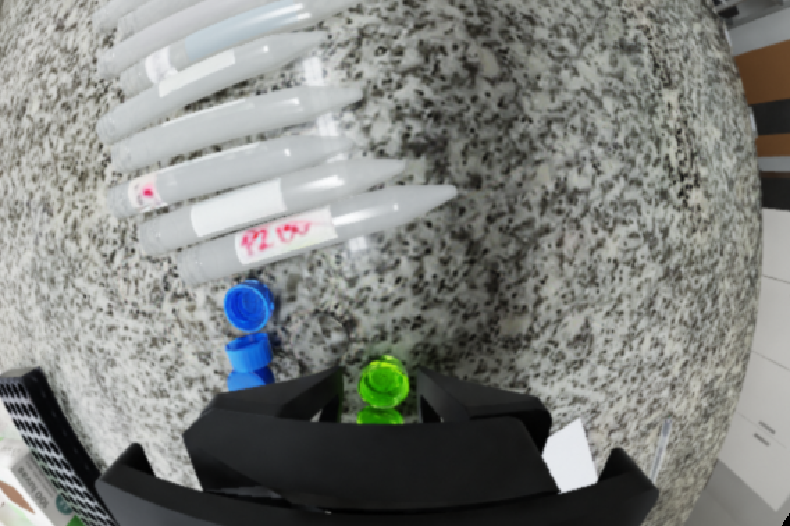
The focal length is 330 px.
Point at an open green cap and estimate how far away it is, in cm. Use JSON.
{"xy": [380, 373], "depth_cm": 14.4}
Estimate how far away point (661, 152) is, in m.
0.130
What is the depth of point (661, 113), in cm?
12.6
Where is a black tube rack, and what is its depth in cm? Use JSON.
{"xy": [35, 386], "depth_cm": 13.7}
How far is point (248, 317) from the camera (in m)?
0.140
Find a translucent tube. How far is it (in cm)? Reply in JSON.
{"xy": [258, 196], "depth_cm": 11.7}
